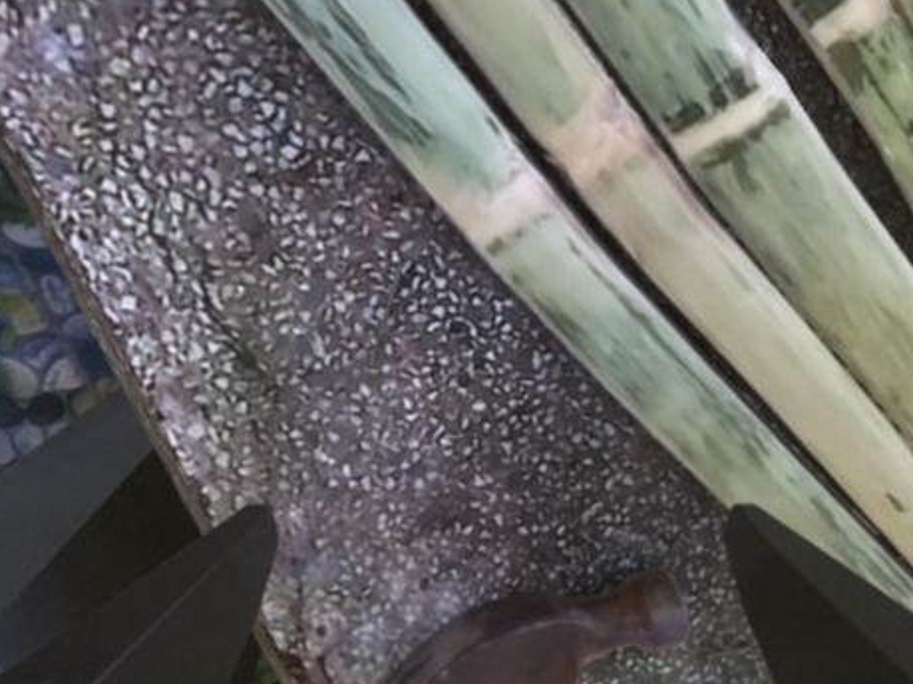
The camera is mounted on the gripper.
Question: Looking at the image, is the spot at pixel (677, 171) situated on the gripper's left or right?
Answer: right

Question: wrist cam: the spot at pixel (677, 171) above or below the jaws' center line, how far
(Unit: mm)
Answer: up: 39 millimeters

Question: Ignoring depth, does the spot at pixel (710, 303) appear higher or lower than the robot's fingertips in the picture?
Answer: higher

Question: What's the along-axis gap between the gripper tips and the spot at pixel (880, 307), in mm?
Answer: about 85 millimeters

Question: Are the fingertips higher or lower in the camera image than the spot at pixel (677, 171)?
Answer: lower

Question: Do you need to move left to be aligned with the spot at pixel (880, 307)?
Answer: nope

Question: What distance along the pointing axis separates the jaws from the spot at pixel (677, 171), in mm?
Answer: about 90 millimeters

